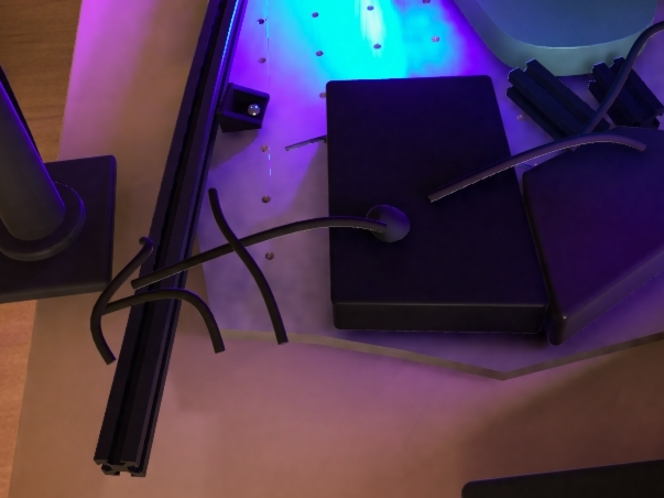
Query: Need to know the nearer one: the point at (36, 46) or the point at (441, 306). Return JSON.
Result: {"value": "point at (441, 306)"}
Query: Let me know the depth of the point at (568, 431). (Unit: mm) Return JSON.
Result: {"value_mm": 423}
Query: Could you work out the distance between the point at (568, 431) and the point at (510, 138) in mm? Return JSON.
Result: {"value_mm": 186}
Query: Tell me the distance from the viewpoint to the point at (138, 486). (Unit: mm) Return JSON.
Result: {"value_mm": 423}
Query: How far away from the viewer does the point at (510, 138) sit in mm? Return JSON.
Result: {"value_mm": 523}
